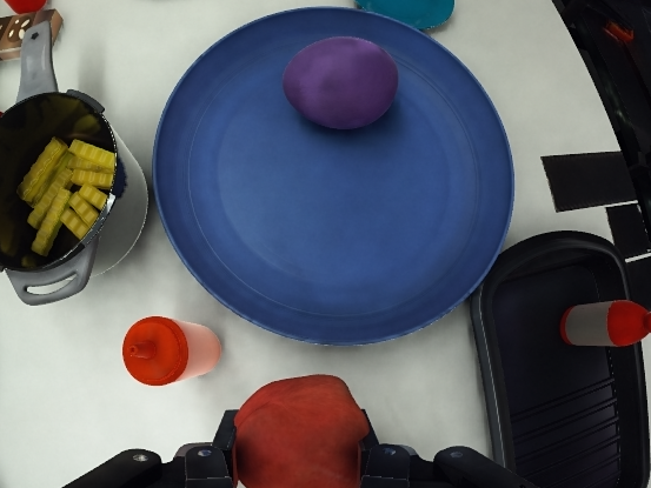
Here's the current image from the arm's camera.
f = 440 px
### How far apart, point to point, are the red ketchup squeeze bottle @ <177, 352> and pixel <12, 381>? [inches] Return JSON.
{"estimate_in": 7.5}

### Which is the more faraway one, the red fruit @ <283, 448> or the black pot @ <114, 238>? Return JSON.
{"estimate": "black pot"}

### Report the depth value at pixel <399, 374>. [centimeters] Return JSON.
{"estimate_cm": 29.4}

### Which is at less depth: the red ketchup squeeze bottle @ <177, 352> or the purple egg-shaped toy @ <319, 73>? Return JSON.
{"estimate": "red ketchup squeeze bottle"}

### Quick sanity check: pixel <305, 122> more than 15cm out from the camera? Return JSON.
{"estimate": true}

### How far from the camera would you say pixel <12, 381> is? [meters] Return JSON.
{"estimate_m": 0.263}

